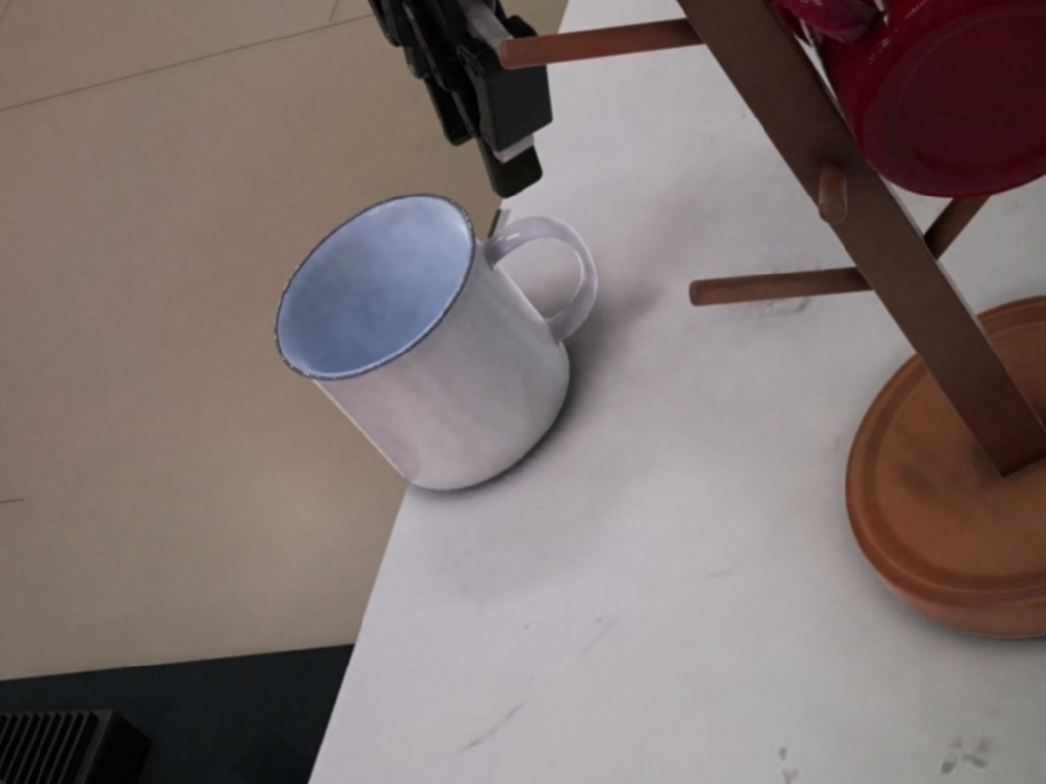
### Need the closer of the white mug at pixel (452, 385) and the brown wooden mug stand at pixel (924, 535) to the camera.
brown wooden mug stand

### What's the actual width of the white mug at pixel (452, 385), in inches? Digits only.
5.4

